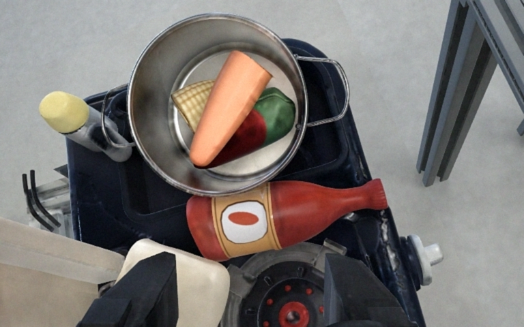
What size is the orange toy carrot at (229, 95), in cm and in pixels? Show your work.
True size ≈ 6.1 cm
Opposite edges: (189, 150), (255, 61)
Size in the image = √((255 - 189)² + (150 - 61)²) = 111 px
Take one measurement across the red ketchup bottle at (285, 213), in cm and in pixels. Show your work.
True size ≈ 10.1 cm
Opposite edges: (190, 231), (386, 196)
Size in the image = √((386 - 190)² + (231 - 196)²) = 199 px
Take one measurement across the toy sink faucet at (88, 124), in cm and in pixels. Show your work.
True size ≈ 2.3 cm
Opposite edges: (78, 143), (96, 110)
Size in the image = √((96 - 78)² + (143 - 110)²) = 38 px
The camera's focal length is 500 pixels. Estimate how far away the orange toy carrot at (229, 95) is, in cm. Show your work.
Distance from the camera = focal length · true size / size in the image = 500 · 6.1 / 111 = 27.5 cm
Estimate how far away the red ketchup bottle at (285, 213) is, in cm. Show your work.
Distance from the camera = focal length · true size / size in the image = 500 · 10.1 / 199 = 25.4 cm
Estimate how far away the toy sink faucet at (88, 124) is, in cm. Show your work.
Distance from the camera = focal length · true size / size in the image = 500 · 2.3 / 38 = 30.3 cm
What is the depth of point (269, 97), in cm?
28.7
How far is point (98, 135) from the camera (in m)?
0.29
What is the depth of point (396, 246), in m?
0.27
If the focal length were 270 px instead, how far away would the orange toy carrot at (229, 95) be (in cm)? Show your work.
Distance from the camera = focal length · true size / size in the image = 270 · 6.1 / 111 = 14.8 cm
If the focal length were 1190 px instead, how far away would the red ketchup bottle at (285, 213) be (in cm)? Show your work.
Distance from the camera = focal length · true size / size in the image = 1190 · 10.1 / 199 = 60.4 cm
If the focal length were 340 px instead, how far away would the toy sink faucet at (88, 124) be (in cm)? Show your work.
Distance from the camera = focal length · true size / size in the image = 340 · 2.3 / 38 = 20.6 cm
